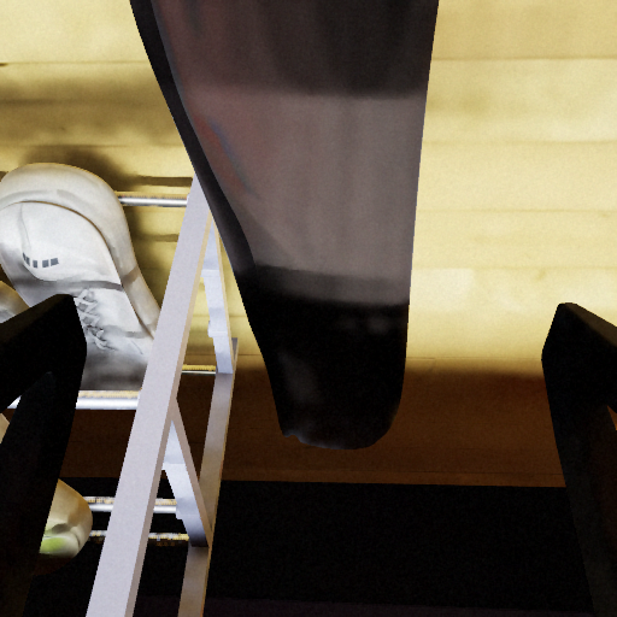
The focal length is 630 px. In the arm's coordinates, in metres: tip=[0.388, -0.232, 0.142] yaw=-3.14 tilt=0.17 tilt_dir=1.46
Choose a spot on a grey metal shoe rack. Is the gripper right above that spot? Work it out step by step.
Grey metal shoe rack: at (198, 240)
Going straight down, the gripper lands at: (324, 72)
Gap right in the picture: about -0.078 m
Gap up in the picture: about -0.186 m
Picture right, in the arm's axes = (cos(yaw), sin(yaw)) = (cos(-3.14), sin(-3.14)) = (-1.000, -0.002)
Picture up, in the arm's axes = (-sin(yaw), cos(yaw)) = (0.002, -1.000)
Move = gap right * picture right + gap up * picture up = -0.078 * (-1.000, -0.002) + (-0.186) * (0.002, -1.000) = (0.078, 0.186) m
Goal = tip + move = (0.388, -0.232) + (0.078, 0.186) = (0.466, -0.046) m
Length of the move = sqrt(0.078^2 + 0.186^2) = 0.202 m
Lined up (within 0.02 m)? 0.202 >= 0.02, so no
